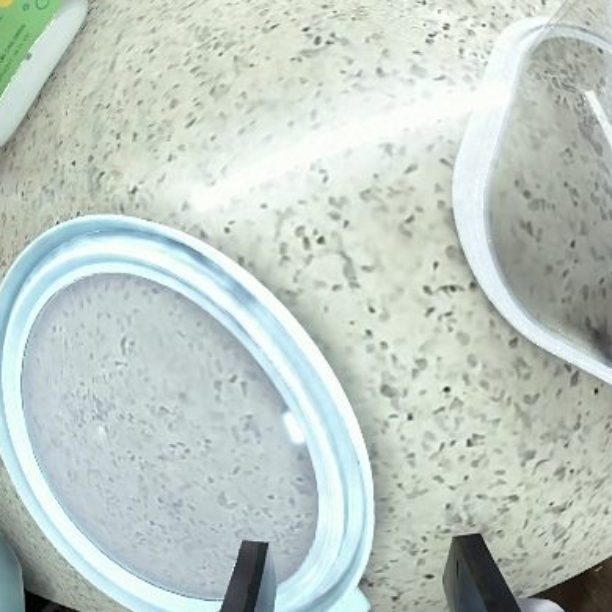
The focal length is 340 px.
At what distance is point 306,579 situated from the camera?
9.9cm

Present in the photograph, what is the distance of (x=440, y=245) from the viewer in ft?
0.297

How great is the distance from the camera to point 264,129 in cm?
9.8

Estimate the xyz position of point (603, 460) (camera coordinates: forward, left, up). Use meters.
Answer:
(0.082, -0.108, -0.056)

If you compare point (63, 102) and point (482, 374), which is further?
point (63, 102)

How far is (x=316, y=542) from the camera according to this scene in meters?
0.100

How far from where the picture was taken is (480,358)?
90 millimetres

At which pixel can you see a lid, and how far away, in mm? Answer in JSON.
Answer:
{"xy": [149, 393], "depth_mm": 108}

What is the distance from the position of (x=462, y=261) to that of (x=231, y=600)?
103 mm

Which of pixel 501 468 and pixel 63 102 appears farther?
pixel 63 102

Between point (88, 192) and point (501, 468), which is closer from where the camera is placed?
point (501, 468)

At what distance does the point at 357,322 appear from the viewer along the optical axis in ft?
0.317

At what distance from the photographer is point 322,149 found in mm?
95

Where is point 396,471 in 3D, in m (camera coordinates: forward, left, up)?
(0.097, -0.028, -0.053)

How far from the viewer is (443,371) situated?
0.304 ft

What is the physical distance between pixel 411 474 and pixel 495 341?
0.163ft

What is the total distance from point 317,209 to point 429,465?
0.086 metres

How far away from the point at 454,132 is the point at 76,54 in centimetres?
18.3
